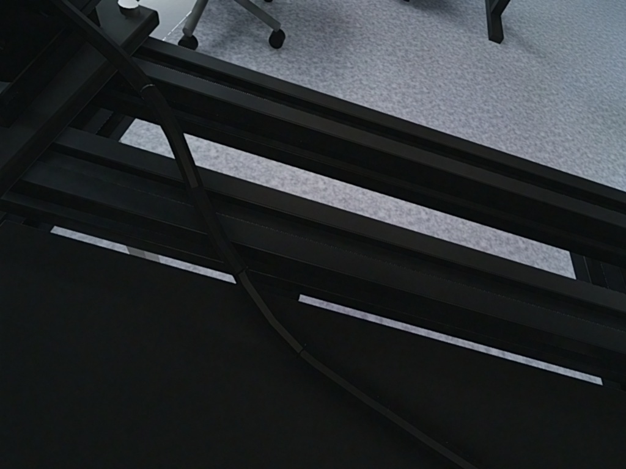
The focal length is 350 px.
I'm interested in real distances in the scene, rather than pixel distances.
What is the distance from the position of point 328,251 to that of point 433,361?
0.065m

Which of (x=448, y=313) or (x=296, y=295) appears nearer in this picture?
(x=448, y=313)

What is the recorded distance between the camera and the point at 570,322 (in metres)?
0.143

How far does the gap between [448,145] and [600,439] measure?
14.6 centimetres

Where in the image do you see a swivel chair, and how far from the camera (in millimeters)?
(252, 8), 1389 millimeters

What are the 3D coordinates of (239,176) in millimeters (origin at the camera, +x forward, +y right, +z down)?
(1076, -225, -178)

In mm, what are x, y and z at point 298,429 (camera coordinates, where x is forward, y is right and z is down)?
(123, -5, 68)

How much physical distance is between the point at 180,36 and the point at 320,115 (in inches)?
58.10

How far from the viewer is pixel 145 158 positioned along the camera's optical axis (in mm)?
139

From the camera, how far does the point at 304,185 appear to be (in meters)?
1.115

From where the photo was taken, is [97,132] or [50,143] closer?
[50,143]

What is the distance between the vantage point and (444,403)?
139 mm

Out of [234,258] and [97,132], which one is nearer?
[234,258]

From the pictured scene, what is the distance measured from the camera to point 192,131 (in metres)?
0.186

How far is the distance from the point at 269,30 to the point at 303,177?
821mm

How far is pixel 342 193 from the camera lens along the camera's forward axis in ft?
3.711

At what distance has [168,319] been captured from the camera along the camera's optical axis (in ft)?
0.434

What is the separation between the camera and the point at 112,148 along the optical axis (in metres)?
0.138
